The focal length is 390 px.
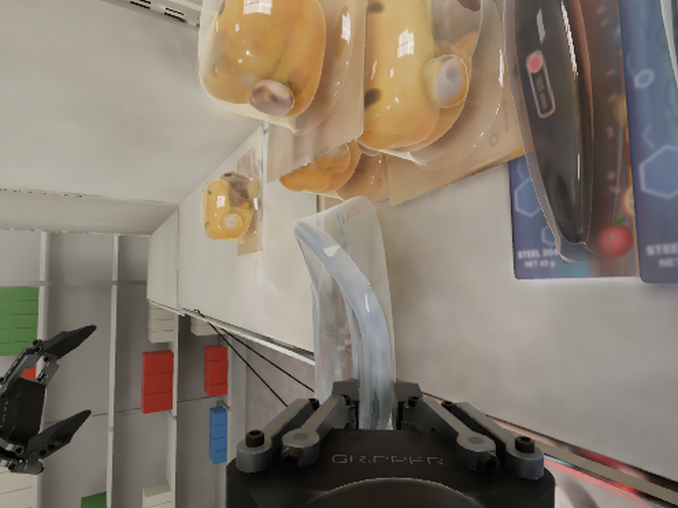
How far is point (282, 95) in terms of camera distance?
8.28 inches

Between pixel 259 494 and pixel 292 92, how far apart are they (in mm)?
191

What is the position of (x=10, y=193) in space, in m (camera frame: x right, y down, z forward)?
(-0.854, -0.157, 1.050)

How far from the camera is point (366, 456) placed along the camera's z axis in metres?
0.12

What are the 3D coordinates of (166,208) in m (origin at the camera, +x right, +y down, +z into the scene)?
(-0.545, -0.143, 1.259)

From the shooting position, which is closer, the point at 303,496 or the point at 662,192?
the point at 303,496

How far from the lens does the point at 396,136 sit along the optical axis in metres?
0.21

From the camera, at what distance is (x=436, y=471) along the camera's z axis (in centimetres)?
10.8

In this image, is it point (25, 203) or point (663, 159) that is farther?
point (25, 203)

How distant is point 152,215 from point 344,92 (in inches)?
52.71

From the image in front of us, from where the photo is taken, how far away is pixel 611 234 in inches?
6.21

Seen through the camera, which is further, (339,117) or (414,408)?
(339,117)

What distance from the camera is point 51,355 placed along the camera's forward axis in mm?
449

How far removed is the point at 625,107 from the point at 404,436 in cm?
15.5

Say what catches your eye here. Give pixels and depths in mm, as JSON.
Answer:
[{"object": "yellow toy pack", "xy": [291, 40], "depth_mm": 200}, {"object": "yellow blister pack", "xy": [240, 208], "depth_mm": 562}, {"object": "tool pack", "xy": [596, 218], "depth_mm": 155}]

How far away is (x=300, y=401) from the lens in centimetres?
14.2

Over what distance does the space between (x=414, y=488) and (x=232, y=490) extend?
53 millimetres

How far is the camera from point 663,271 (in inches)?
5.51
